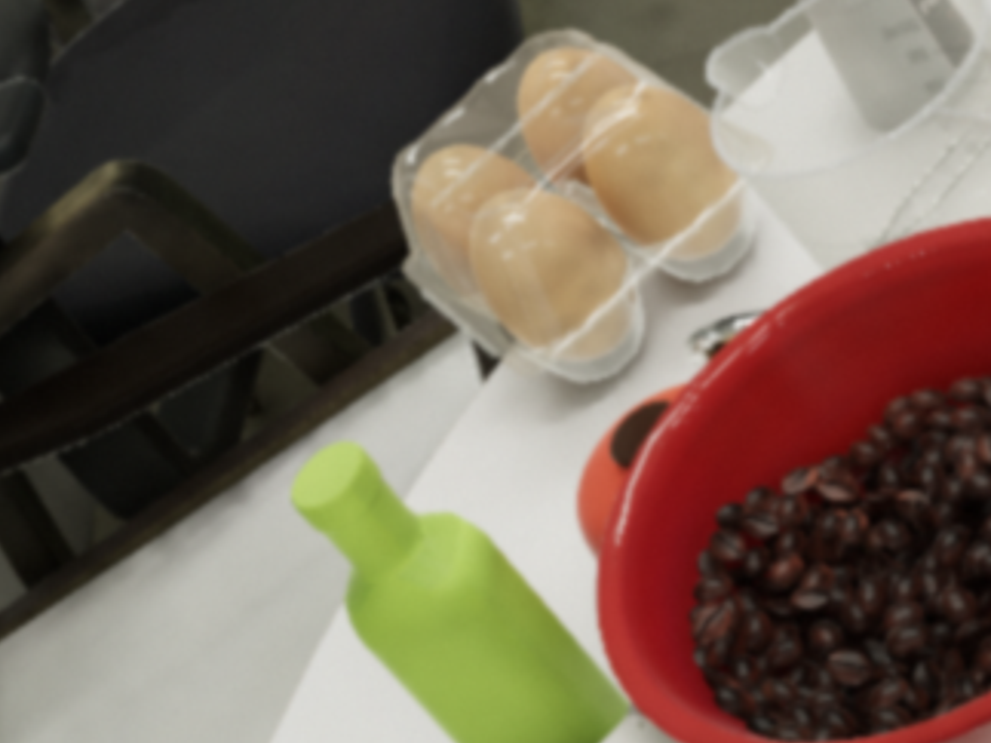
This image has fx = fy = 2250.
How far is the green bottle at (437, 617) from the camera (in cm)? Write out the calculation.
Physical span ≈ 4.1 cm
Edge pixels: (383, 666), (505, 557)
Span in pixels = √((505 − 383)² + (666 − 557)²) = 164 px
Distance = focal length × physical span ÷ span in pixels = 2250 × 4.1 ÷ 164 = 56.2 cm
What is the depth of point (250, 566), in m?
1.369
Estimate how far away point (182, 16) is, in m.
1.867
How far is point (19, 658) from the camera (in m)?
1.476
